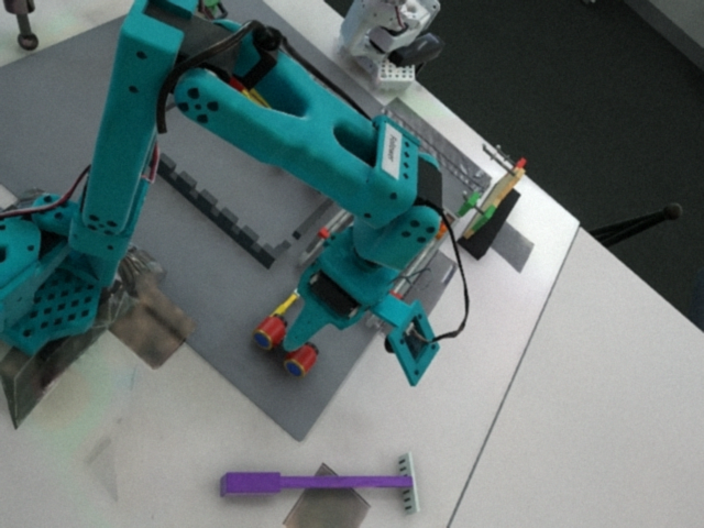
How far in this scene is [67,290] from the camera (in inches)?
16.95

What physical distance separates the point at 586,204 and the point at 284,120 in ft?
6.860

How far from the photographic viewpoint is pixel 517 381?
0.613 meters

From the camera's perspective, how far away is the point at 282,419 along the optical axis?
481 millimetres

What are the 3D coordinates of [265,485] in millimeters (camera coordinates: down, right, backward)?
(157, -61, -433)

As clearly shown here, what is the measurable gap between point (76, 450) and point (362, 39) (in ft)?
1.731

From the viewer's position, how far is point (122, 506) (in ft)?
1.322

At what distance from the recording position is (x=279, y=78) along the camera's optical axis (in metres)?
0.313

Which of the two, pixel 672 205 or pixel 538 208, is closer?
pixel 538 208

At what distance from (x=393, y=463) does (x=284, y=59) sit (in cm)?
33.9

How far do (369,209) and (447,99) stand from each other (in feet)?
6.245

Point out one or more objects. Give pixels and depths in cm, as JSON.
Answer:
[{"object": "twin red cylinders", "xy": [270, 338], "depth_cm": 48.7}, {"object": "board", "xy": [495, 201], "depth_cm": 65.4}]

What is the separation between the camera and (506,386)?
604 millimetres

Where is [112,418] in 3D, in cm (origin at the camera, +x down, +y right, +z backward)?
(10.8, -16.7, -42.7)

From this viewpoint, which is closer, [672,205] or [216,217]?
[216,217]

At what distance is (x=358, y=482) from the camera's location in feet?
1.527

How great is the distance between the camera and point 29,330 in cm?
40.7

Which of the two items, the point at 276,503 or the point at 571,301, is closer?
the point at 276,503
